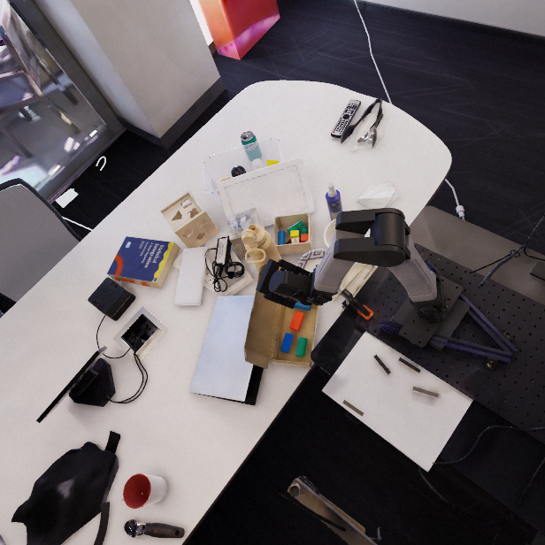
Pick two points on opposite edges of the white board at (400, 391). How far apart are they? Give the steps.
True size ≈ 20.0 cm
Edges: (374, 431), (418, 365)
Size in pixels = √((418 − 374)² + (431 − 365)²) = 79 px
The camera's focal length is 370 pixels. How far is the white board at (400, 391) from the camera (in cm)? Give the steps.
Depth = focal length × true size / size in pixels = 370 × 20.0 / 79 = 93.7 cm
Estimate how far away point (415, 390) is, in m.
0.912
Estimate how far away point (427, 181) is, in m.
1.354
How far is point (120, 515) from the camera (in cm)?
111.6
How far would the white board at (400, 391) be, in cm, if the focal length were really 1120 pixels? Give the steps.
Depth = focal length × true size / size in pixels = 1120 × 20.0 / 79 = 283.5 cm
